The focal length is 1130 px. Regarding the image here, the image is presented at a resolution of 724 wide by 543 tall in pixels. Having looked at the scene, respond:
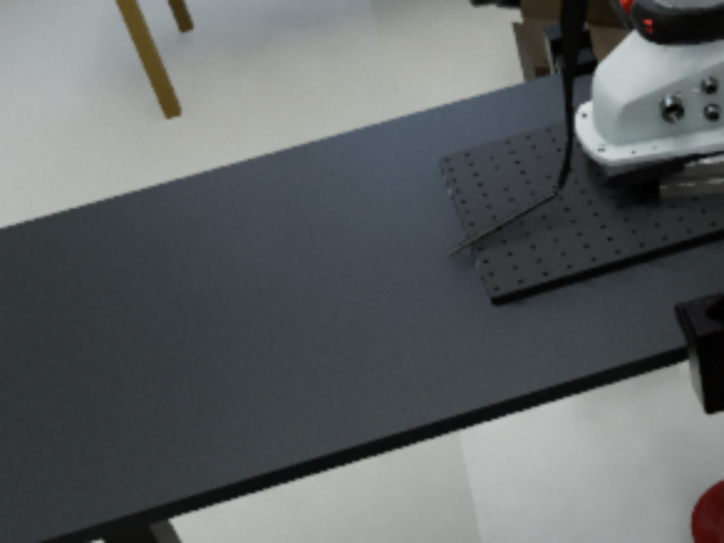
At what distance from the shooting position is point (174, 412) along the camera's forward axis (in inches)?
43.69

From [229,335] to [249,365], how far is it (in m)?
0.063

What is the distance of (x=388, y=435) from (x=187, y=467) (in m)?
0.185

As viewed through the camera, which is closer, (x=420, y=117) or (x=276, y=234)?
(x=276, y=234)

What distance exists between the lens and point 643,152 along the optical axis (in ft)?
3.719

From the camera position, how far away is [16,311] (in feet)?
4.408

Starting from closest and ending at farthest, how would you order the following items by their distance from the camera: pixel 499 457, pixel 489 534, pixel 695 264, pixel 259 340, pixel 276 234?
pixel 695 264 < pixel 259 340 < pixel 276 234 < pixel 489 534 < pixel 499 457

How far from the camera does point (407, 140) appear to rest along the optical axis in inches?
56.44

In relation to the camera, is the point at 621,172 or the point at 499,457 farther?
the point at 499,457

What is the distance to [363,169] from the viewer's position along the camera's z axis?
1.401 m

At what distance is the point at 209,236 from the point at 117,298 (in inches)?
5.13

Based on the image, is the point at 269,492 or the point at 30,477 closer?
the point at 30,477

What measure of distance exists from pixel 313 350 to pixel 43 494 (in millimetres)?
274

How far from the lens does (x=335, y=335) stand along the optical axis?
113.9 cm

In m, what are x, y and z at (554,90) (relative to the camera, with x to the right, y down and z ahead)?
(0.247, -0.233, 1.440)

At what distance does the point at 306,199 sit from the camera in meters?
1.378

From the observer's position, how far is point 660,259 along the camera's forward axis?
1094 mm

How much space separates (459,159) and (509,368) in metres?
0.378

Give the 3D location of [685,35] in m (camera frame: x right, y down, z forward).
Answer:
(0.317, -0.232, 1.084)

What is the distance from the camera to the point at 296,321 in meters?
1.178

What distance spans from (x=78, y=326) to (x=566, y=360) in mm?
560

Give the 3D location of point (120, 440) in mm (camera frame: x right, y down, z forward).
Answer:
(-223, 158, 1099)

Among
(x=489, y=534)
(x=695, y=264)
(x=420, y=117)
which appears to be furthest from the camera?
(x=489, y=534)
